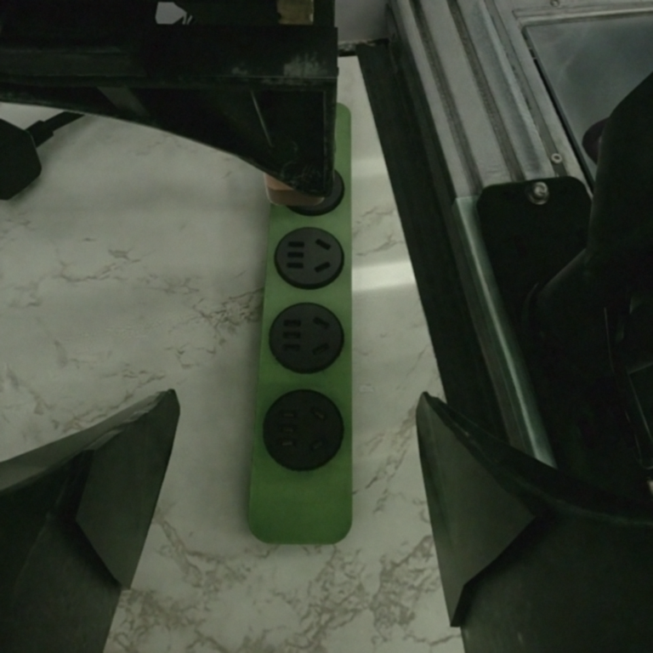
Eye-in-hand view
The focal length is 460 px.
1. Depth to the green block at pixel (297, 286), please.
Approximately 238mm.
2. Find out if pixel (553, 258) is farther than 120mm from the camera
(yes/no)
Yes.
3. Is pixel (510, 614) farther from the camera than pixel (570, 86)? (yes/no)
No.
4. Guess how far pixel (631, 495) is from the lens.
Approximately 223mm.
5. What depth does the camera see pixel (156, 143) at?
Approximately 307mm.
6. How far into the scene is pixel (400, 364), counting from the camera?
Approximately 256mm.
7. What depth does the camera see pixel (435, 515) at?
Approximately 127mm.
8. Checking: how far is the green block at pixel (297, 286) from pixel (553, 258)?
Approximately 152mm.
